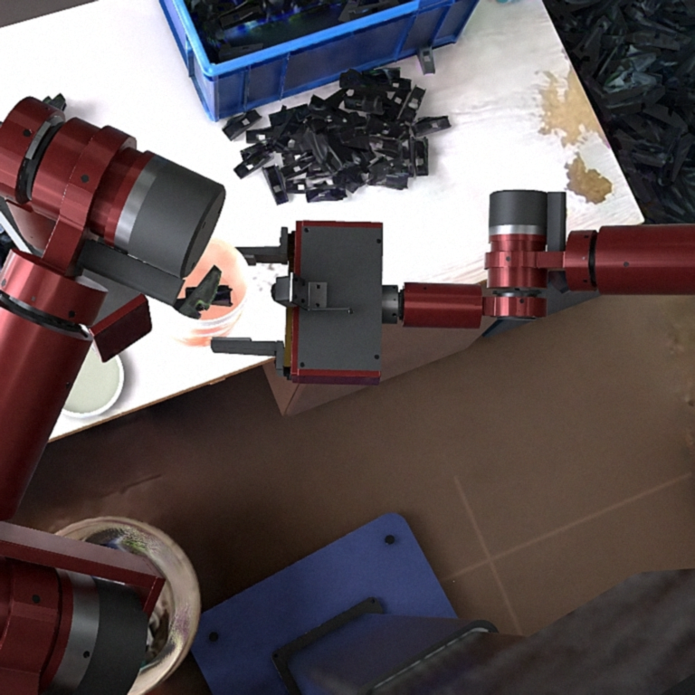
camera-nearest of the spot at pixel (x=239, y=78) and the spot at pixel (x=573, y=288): The spot at pixel (x=573, y=288)
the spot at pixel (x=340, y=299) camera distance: 1.016 metres
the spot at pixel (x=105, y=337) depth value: 0.735 metres
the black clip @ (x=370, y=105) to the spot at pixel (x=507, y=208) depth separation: 0.214 metres
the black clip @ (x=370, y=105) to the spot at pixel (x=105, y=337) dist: 0.593 metres
